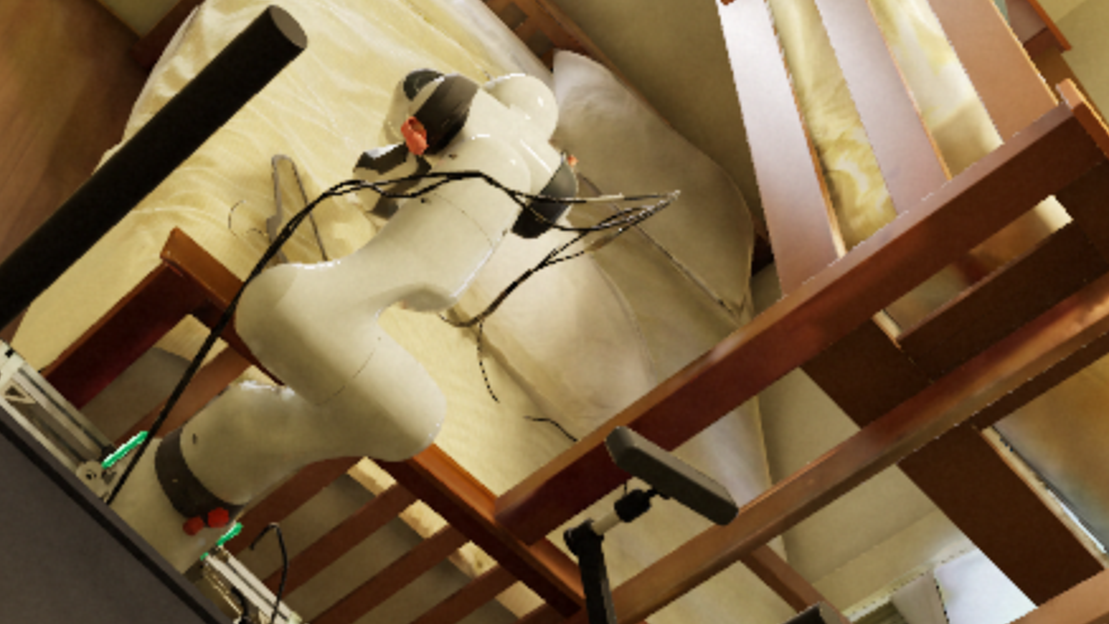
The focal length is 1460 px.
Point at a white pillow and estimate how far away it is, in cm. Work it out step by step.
Pixel: (617, 150)
Endpoints: (553, 82), (750, 262)
Apparent size = sqrt((750 - 553)^2 + (262 - 82)^2) = 267 px
True size ≈ 66.5 cm
Distance = focal length * true size / apparent size = 1460 * 66.5 / 267 = 363.6 cm
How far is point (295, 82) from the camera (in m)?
2.577
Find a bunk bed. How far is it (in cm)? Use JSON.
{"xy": [1021, 348], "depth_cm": 176.4}
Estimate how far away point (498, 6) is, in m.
3.725
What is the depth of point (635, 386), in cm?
254.6
